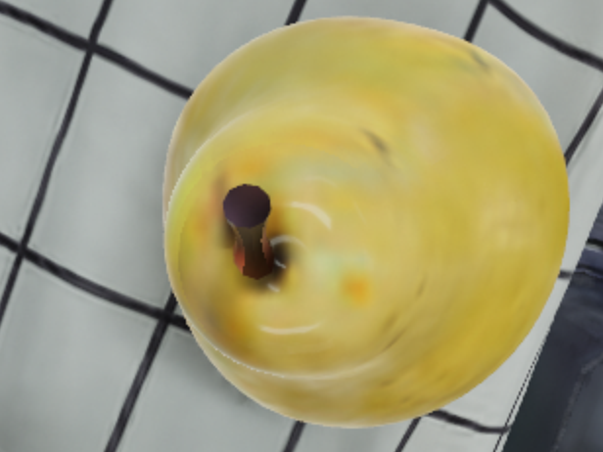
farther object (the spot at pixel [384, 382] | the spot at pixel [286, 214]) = The spot at pixel [384, 382].
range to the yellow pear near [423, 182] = 9.6 cm.
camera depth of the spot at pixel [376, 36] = 12.3 cm.
